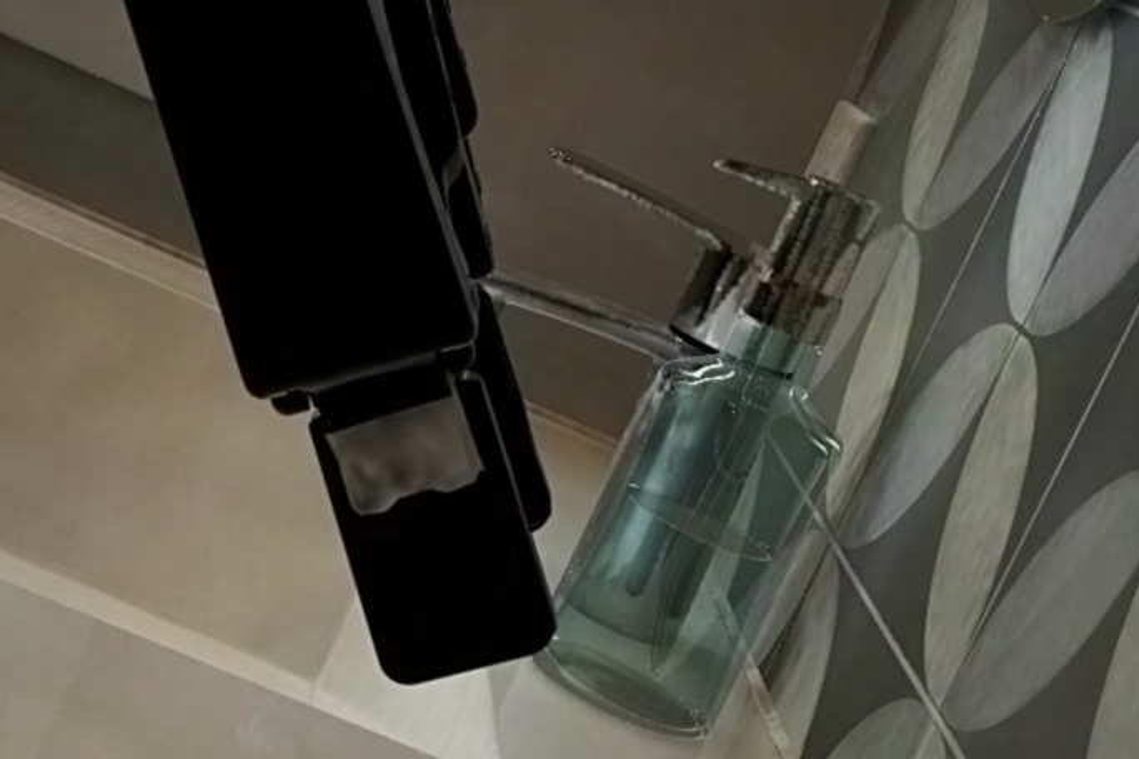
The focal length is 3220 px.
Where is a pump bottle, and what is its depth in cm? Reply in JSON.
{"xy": [728, 453], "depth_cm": 107.8}
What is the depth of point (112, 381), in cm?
145.2
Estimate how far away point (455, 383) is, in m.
0.404
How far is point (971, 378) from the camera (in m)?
1.131
